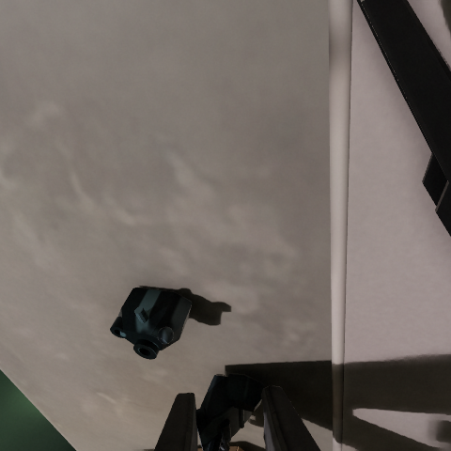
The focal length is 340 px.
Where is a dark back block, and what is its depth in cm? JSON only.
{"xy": [148, 334], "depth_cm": 7.8}
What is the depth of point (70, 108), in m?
0.062
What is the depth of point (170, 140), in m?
0.060
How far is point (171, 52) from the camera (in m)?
0.051
